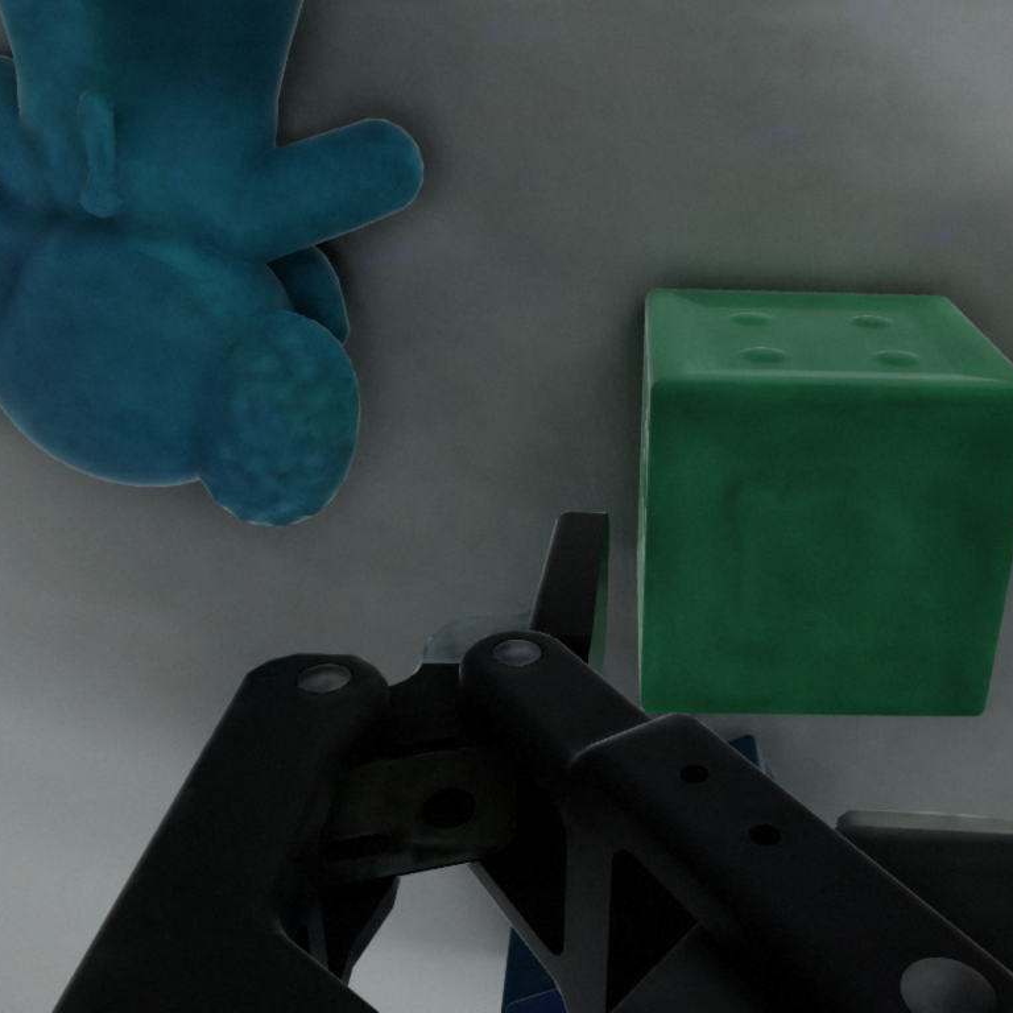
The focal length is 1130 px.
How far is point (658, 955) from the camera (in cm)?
10.2
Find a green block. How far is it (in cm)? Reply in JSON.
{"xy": [828, 492], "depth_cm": 16.1}
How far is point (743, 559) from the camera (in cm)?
16.5
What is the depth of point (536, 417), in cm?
21.2
